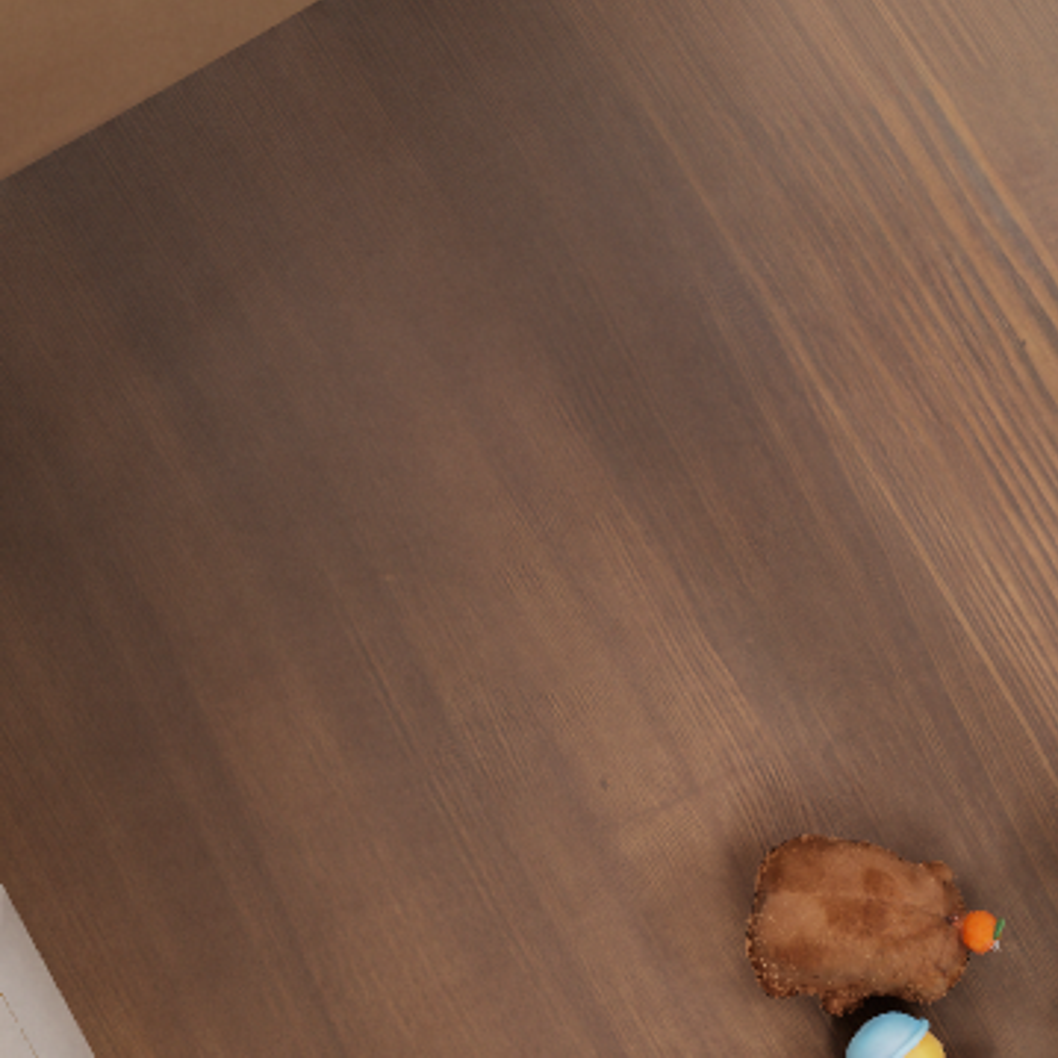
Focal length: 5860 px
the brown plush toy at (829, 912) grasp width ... 12 centimetres
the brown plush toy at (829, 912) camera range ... 302 centimetres
